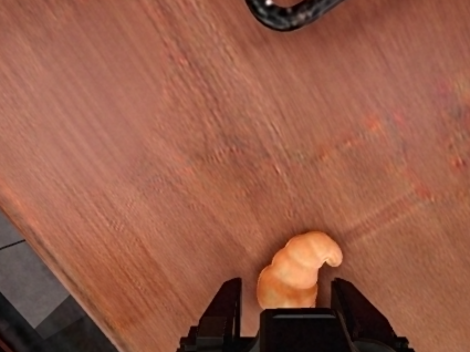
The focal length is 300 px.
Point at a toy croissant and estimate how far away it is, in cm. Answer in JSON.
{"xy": [290, 277], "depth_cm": 15.9}
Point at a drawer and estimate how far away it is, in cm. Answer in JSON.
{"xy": [306, 11], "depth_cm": 11.6}
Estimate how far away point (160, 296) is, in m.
0.187
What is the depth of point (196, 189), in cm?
17.3
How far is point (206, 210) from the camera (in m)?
0.175
